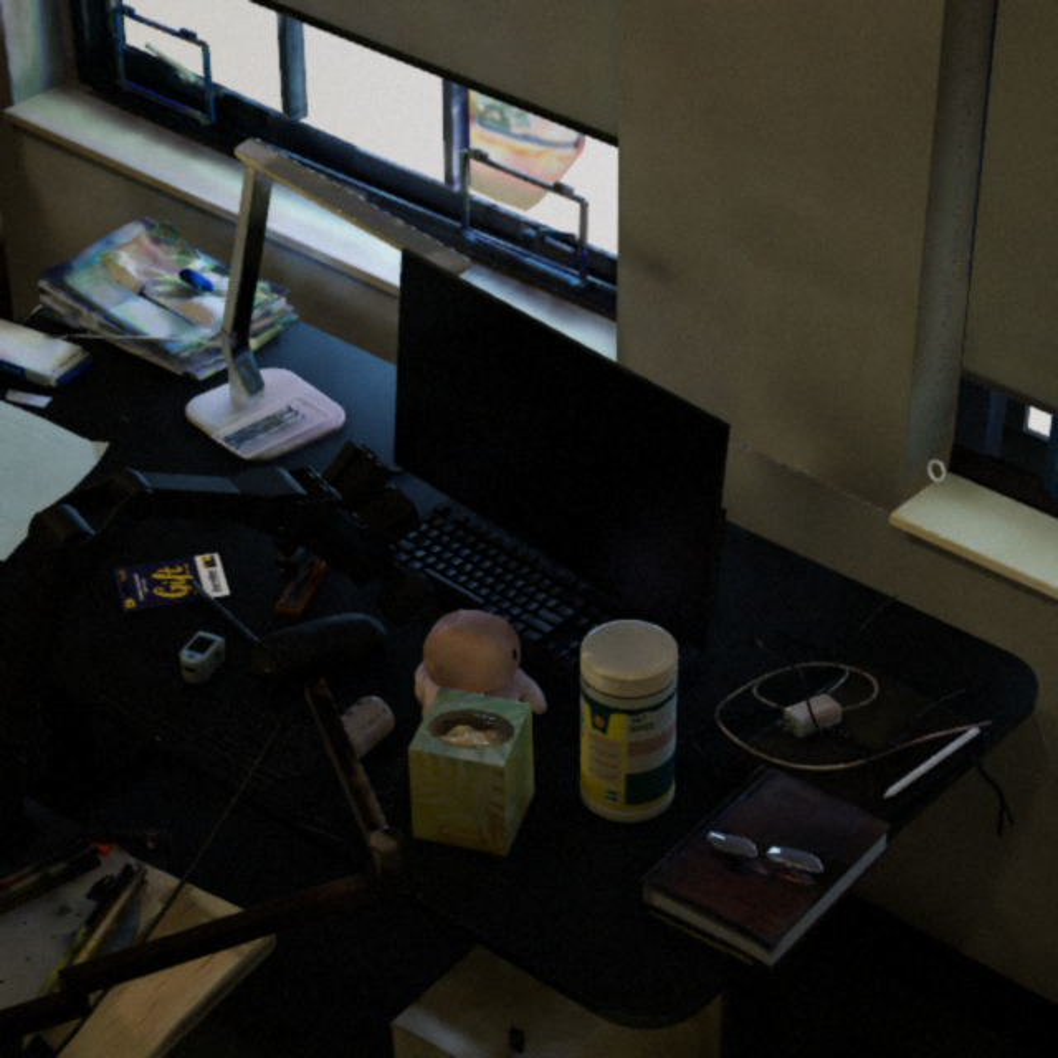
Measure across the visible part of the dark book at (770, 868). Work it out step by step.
Actual size ≈ 17.6 cm
Endpoints: (711, 811), (823, 919)
Apparent size = √((823 - 711)² + (919 - 811)²) = 156 px
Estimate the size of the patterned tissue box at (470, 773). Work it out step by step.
Actual size ≈ 17.1 cm
Endpoints: (457, 846), (484, 696)
Apparent size = √((484 - 457)² + (846 - 696)²) = 152 px
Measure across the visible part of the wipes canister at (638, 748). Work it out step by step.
Actual size ≈ 10.6 cm
Endpoints: (580, 747), (674, 749)
Apparent size = √((674 - 580)² + (749 - 747)²) = 94 px
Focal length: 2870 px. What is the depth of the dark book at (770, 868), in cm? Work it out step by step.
Depth = focal length · actual size / apparent size = 2870 · 17.6 / 156 = 323.8 cm
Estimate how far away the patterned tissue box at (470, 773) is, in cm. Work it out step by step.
Depth = focal length · actual size / apparent size = 2870 · 17.1 / 152 = 322.9 cm
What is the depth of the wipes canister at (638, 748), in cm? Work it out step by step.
Depth = focal length · actual size / apparent size = 2870 · 10.6 / 94 = 323.6 cm
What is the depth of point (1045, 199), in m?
3.37
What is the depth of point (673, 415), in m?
3.26
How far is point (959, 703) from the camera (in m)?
3.43
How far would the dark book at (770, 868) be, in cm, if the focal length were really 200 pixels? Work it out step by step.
Depth = focal length · actual size / apparent size = 200 · 17.6 / 156 = 22.6 cm
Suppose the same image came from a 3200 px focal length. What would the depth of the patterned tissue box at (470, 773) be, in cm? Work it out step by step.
Depth = focal length · actual size / apparent size = 3200 · 17.1 / 152 = 360.0 cm
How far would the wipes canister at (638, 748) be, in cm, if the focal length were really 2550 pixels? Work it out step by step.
Depth = focal length · actual size / apparent size = 2550 · 10.6 / 94 = 287.6 cm
